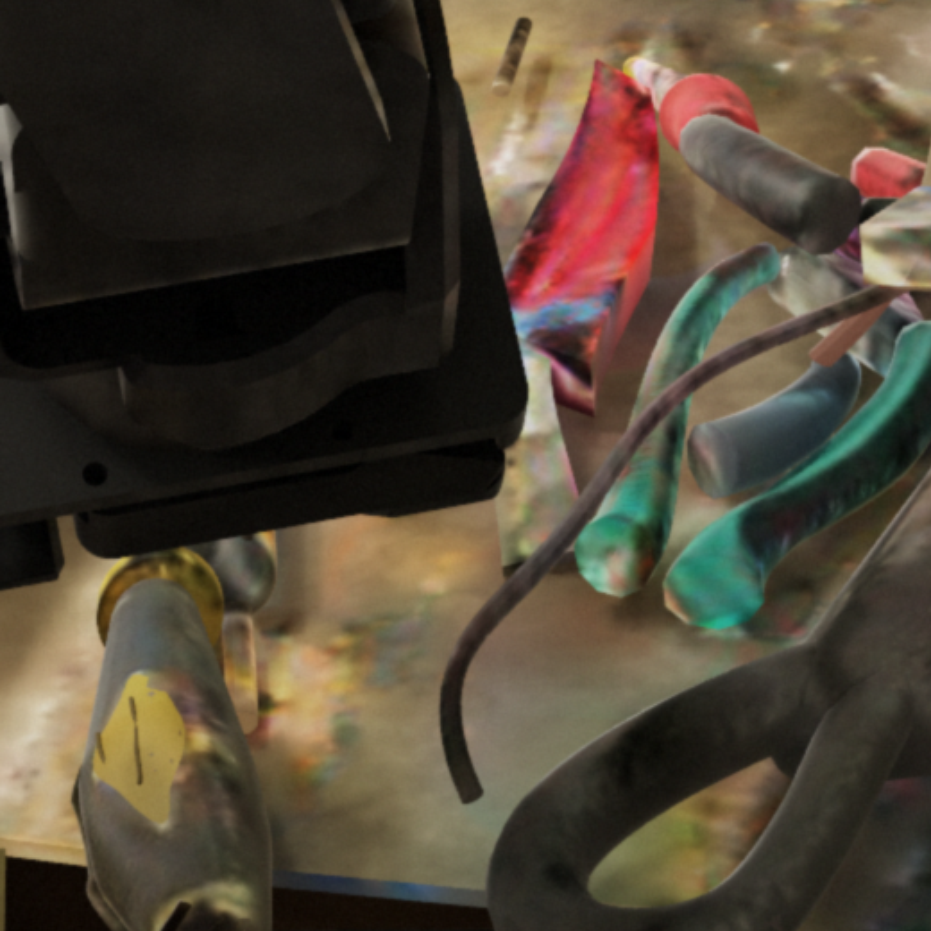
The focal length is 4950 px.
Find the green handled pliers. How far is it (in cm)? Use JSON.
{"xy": [811, 503], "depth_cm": 98.5}
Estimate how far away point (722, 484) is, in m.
0.98
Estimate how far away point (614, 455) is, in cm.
92.2
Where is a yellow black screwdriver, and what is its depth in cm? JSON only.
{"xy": [149, 819], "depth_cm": 87.4}
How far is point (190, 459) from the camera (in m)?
0.79
